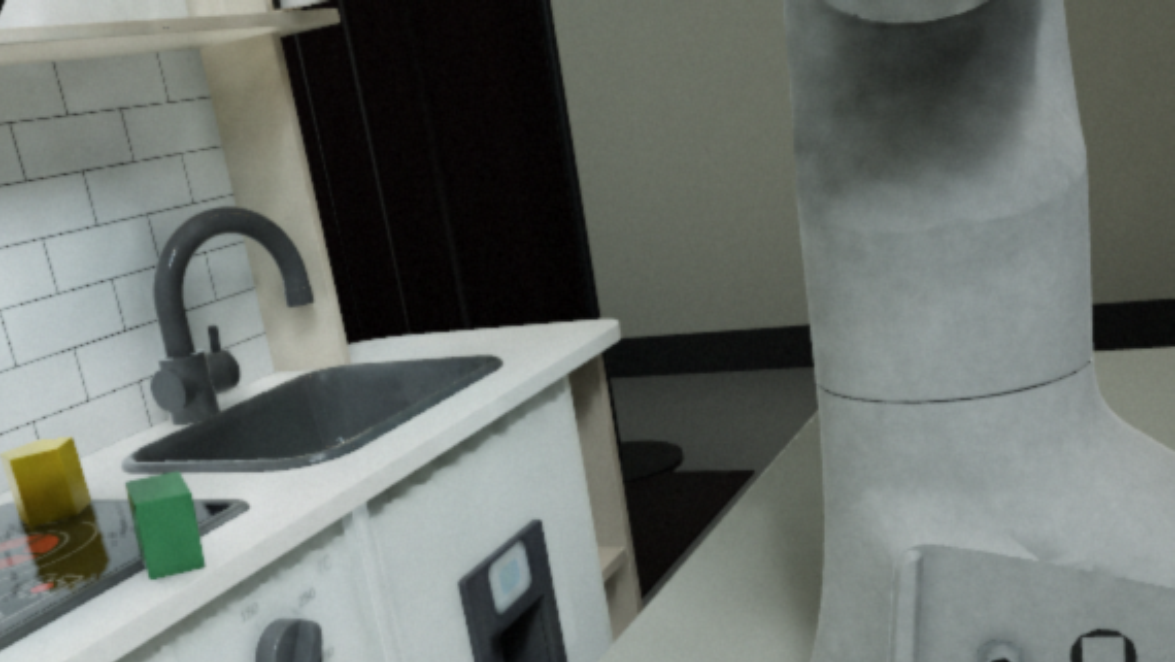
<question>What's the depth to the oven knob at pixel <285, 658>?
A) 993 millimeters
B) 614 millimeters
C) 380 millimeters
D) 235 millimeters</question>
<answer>B) 614 millimeters</answer>
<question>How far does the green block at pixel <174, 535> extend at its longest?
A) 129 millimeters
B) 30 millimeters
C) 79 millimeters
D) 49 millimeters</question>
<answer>D) 49 millimeters</answer>
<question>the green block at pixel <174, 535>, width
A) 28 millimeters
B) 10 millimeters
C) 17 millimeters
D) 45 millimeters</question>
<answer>A) 28 millimeters</answer>
